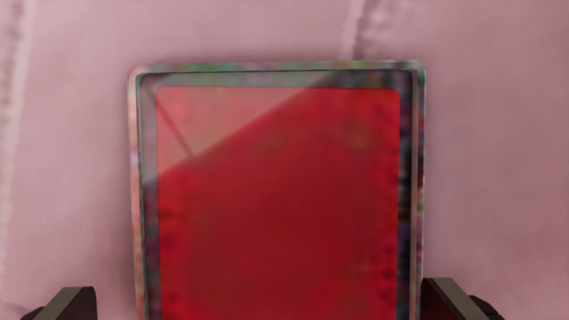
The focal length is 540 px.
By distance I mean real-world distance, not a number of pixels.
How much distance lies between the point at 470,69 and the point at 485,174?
3.2 cm

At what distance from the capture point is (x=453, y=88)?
0.518 ft

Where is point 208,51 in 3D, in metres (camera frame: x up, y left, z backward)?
(0.031, 0.021, -0.153)

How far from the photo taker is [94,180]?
157 millimetres

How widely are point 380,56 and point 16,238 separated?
0.119m

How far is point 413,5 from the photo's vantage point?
15.4 centimetres

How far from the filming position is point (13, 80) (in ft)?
0.496

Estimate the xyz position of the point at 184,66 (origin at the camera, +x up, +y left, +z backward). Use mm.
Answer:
(23, 25, -135)

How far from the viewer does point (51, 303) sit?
126 mm

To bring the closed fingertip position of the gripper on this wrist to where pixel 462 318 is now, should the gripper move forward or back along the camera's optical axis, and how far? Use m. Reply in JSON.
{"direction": "back", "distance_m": 0.033}

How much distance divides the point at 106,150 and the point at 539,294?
0.139 meters

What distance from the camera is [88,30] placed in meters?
0.150

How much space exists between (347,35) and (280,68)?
29 millimetres

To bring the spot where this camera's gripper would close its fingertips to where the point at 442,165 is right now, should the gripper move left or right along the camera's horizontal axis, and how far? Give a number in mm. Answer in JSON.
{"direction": "right", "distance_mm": 54}

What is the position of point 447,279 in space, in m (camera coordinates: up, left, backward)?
(-0.030, -0.042, -0.138)

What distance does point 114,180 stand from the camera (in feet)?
0.515

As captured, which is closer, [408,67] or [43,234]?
[408,67]

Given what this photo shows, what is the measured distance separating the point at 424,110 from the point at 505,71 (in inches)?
1.42

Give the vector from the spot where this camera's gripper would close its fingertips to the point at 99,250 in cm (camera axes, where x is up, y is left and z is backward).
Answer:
(1.3, 4.8, -1.1)

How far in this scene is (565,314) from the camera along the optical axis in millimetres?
171

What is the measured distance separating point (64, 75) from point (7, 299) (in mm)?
69

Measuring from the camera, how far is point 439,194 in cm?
16.3

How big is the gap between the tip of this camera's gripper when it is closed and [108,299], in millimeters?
48

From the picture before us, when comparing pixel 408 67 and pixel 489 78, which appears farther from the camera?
pixel 489 78
